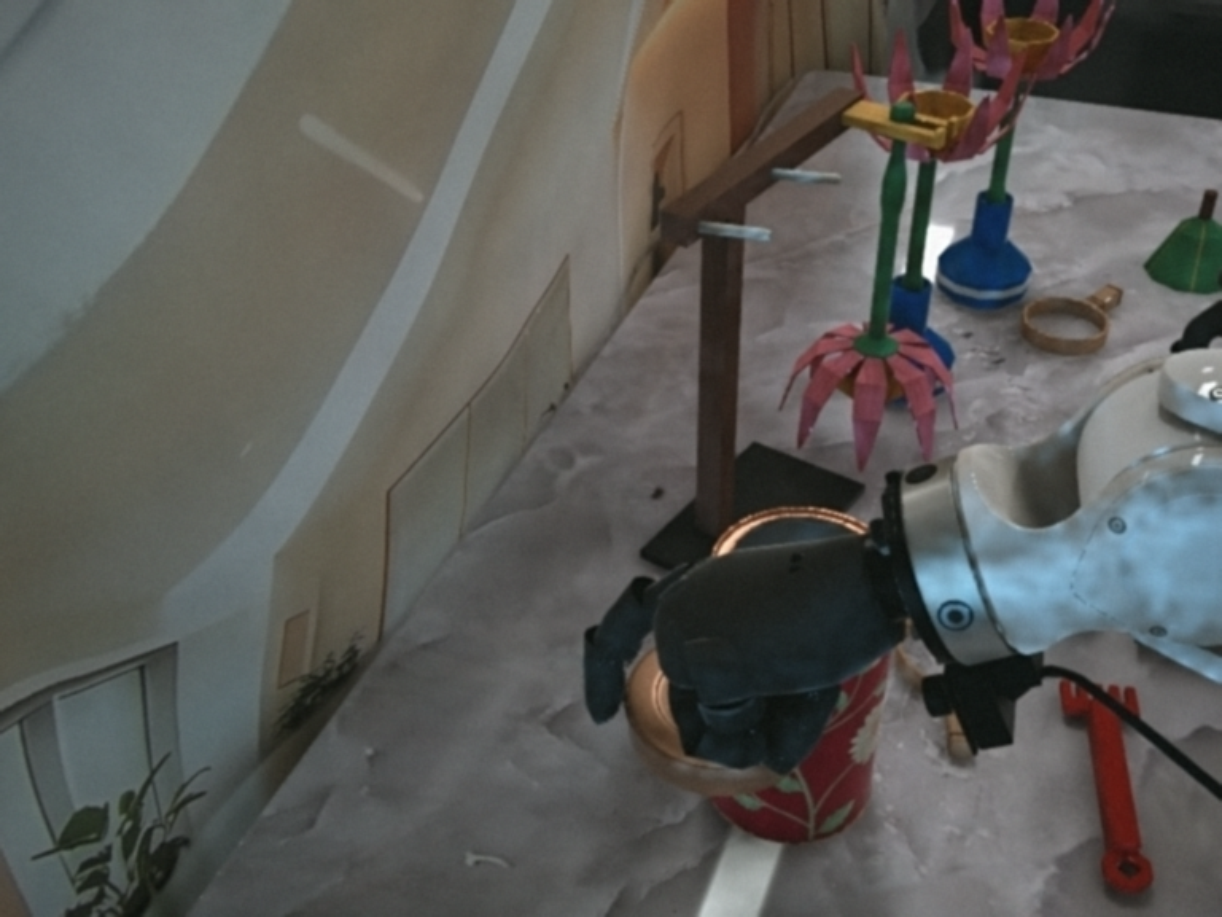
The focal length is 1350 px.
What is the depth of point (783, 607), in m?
0.525
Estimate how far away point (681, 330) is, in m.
1.234
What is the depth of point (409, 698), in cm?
88.5
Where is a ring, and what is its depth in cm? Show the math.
Pixel: (1076, 347)
Endpoints: (1021, 335), (1107, 317)
Size in pixels = sqrt((1107 - 1021)^2 + (335 - 317)^2) = 88 px
Actual size: about 7.8 cm
Distance from the camera = focal length * actual size / size in pixels = 1350 * 7.8 / 88 = 119.7 cm
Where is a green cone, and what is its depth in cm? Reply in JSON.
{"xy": [1184, 269], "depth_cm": 126.2}
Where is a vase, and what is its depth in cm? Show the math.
Pixel: (996, 284)
Endpoints: (964, 237), (1030, 279)
Size in pixels = sqrt((1030 - 964)^2 + (279 - 237)^2) = 78 px
Actual size: about 7.2 cm
Distance from the camera = focal length * actual size / size in pixels = 1350 * 7.2 / 78 = 124.6 cm
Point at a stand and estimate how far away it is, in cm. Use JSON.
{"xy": [770, 468], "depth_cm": 105.5}
